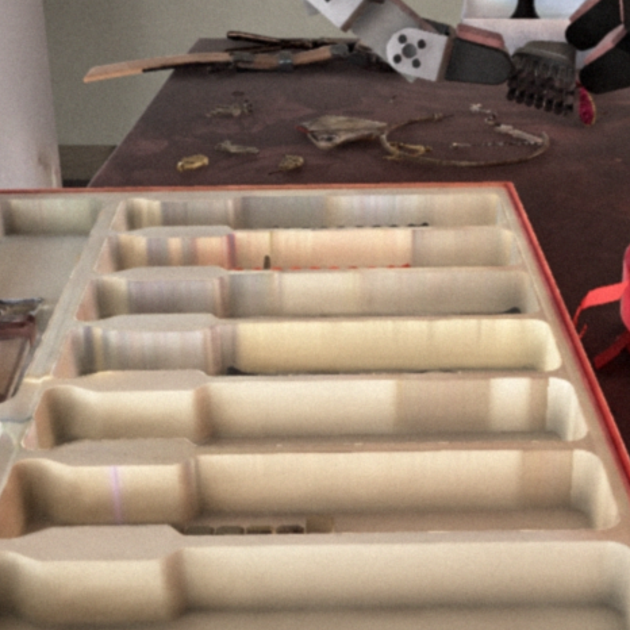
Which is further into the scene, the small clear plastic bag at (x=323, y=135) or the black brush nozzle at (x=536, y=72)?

the small clear plastic bag

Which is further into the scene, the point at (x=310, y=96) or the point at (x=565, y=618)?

the point at (x=310, y=96)

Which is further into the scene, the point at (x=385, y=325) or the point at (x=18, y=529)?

the point at (x=385, y=325)

